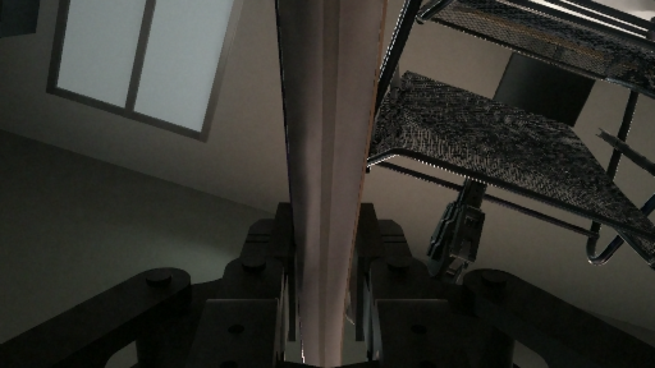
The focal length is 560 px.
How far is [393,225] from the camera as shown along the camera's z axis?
0.492 ft

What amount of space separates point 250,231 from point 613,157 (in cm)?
59.3

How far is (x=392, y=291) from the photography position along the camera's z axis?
0.11 m

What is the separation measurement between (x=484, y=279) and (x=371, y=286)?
2.2 cm

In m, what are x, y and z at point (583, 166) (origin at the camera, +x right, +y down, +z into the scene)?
(0.260, -0.018, 0.568)

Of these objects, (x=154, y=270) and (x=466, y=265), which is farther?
(x=466, y=265)

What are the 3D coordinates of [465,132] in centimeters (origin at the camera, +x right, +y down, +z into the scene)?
(13.2, -5.0, 53.9)

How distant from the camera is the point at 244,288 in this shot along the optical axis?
0.354ft

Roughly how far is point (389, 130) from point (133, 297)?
0.44 m

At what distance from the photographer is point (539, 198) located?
42.3cm

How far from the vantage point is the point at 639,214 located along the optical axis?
0.48 metres

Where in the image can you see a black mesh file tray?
(548, 133)

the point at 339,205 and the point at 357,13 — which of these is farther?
the point at 339,205

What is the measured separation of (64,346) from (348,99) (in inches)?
2.61

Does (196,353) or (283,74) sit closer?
(196,353)

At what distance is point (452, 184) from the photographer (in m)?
0.61

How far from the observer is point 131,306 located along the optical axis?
0.333ft

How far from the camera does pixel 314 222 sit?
0.413 ft
